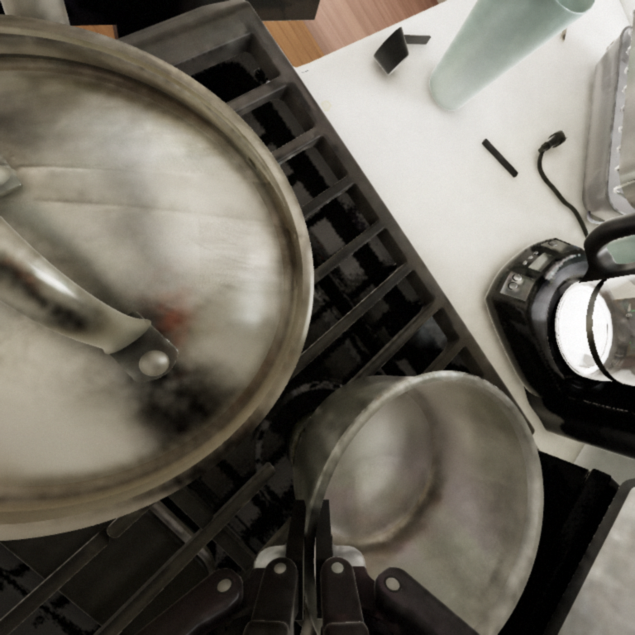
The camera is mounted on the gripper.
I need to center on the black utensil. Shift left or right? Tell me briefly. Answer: Right, as far as I can tell.
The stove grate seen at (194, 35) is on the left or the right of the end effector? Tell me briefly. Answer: Going by the photo, left.
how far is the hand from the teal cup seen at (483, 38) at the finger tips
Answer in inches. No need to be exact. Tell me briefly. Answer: My estimate: 17 inches.
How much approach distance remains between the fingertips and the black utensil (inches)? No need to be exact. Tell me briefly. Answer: The black utensil: 5 inches.
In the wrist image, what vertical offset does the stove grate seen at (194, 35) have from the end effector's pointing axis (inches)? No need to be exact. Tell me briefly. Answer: Just 13 inches up.
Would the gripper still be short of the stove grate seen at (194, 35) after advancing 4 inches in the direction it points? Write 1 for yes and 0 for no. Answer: 0
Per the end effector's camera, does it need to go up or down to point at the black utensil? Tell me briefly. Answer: Up, toward the black utensil.
